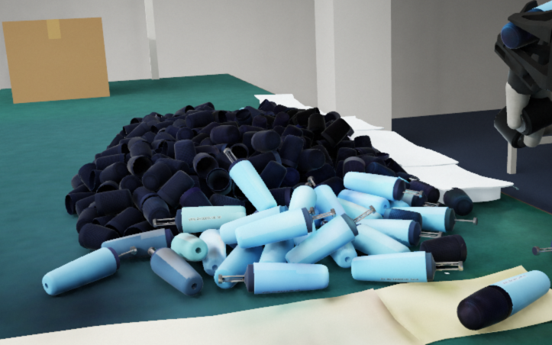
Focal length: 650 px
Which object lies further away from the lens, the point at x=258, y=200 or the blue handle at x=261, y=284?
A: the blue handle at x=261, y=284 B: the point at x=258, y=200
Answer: B
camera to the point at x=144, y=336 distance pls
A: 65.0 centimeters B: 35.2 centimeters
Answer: A
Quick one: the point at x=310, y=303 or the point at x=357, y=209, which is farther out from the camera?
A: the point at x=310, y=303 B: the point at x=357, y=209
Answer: B
